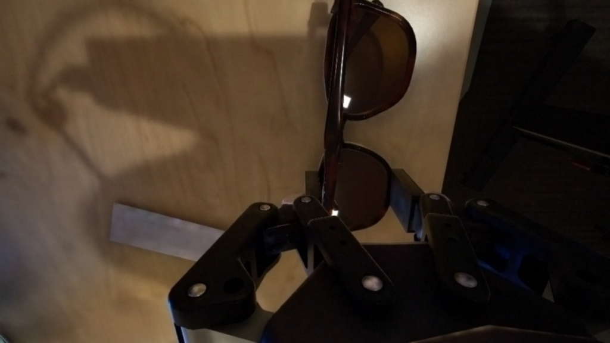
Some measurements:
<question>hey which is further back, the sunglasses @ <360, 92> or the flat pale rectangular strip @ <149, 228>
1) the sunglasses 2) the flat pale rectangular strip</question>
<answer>2</answer>
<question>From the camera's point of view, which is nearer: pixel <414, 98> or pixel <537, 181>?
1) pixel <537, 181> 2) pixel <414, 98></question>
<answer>2</answer>
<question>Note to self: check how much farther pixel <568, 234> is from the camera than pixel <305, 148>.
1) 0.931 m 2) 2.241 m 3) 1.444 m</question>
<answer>1</answer>
